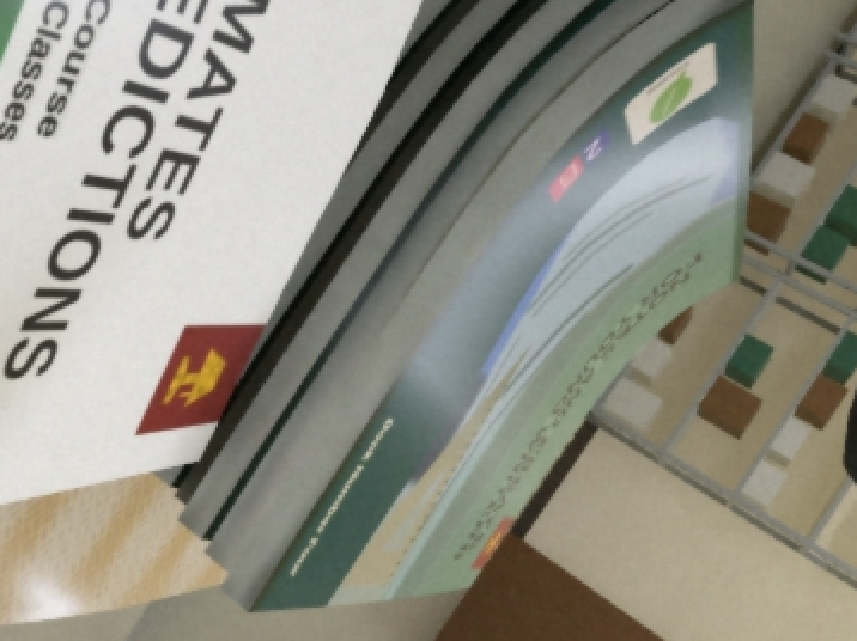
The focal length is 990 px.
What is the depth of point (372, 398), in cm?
26.8
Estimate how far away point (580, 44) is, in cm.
27.2
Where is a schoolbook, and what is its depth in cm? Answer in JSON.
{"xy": [439, 80], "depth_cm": 28.6}
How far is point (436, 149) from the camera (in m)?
0.273
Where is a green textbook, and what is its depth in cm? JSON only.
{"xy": [396, 446], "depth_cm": 29.4}
